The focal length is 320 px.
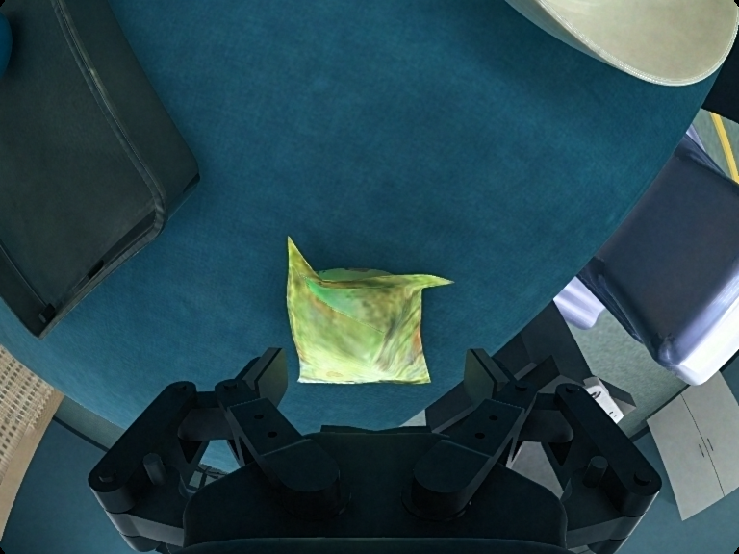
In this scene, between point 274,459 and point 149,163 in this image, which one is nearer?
point 274,459

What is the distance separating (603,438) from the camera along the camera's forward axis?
61 millimetres

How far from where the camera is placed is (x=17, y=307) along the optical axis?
0.166 meters

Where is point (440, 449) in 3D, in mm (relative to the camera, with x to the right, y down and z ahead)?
(15, 37, 59)

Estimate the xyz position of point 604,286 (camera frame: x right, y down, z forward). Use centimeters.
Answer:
(28.9, 1.1, 31.2)

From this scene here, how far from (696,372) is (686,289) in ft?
0.397

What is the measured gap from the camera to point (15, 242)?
15.4 cm

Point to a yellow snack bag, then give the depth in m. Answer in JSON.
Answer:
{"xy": [371, 314], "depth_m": 0.138}

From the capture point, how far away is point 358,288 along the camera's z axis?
15.0 cm

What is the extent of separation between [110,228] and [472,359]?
8.65 inches

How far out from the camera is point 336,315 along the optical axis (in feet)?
0.457

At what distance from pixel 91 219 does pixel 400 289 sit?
0.651ft

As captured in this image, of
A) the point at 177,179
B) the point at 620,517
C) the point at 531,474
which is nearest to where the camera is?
the point at 620,517

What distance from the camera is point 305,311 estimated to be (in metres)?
0.150

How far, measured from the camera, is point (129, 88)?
0.089m

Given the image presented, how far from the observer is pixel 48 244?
15.6cm

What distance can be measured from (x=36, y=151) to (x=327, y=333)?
231 millimetres

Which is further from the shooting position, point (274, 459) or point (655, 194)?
point (655, 194)
